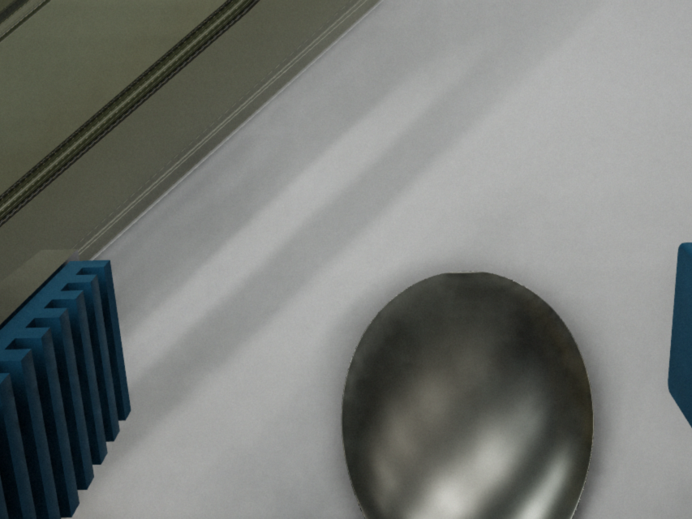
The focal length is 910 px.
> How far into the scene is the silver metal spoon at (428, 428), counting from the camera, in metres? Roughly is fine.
About 0.14 metres.
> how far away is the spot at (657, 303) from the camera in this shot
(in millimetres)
Depth: 148 millimetres.
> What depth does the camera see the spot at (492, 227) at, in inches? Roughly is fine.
I'd estimate 6 inches.
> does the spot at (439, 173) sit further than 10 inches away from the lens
nope
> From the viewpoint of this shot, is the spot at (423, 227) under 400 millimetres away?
yep
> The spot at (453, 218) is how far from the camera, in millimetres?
Depth: 155 millimetres.
